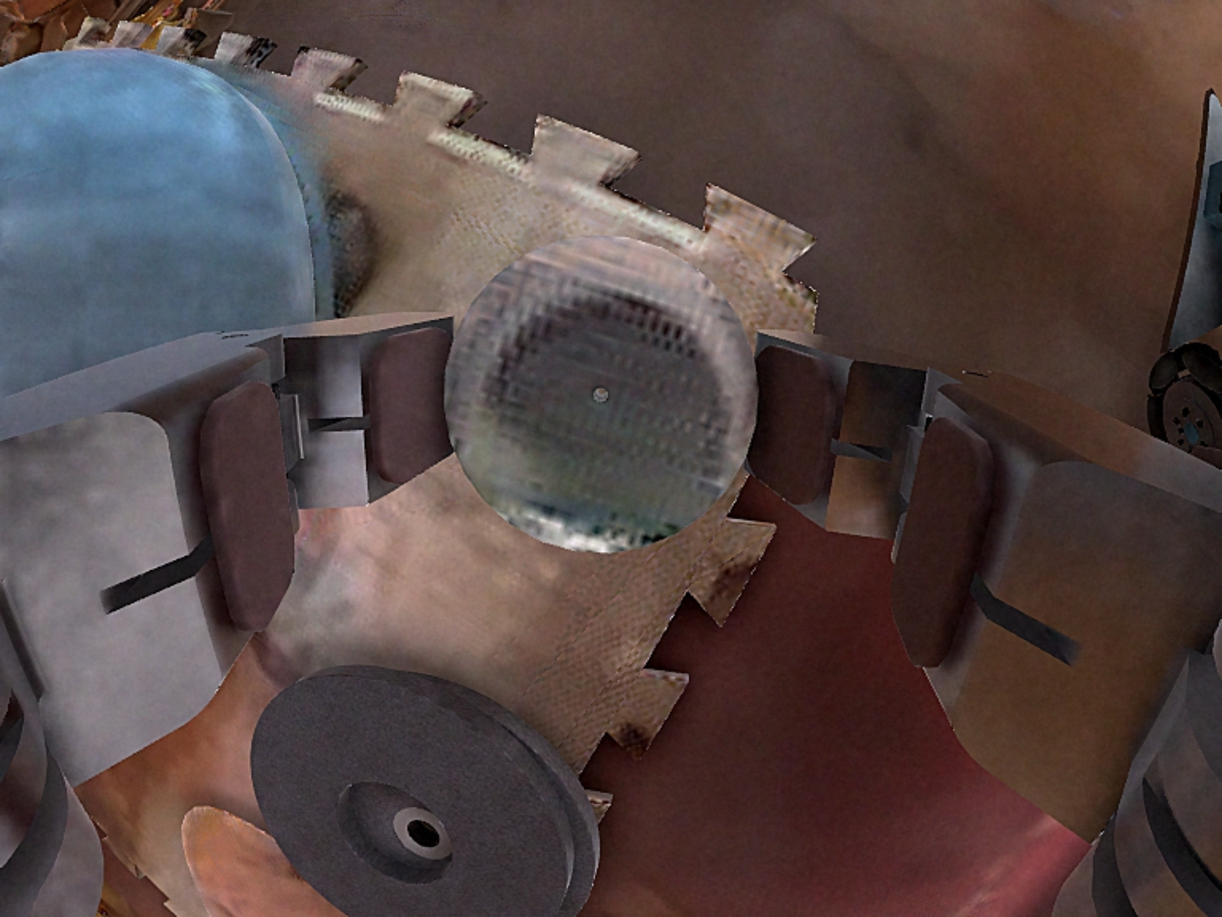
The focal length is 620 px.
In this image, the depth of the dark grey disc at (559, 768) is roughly 0.213 m.
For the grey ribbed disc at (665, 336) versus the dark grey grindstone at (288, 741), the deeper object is the dark grey grindstone.
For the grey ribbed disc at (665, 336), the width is 0.066 m.
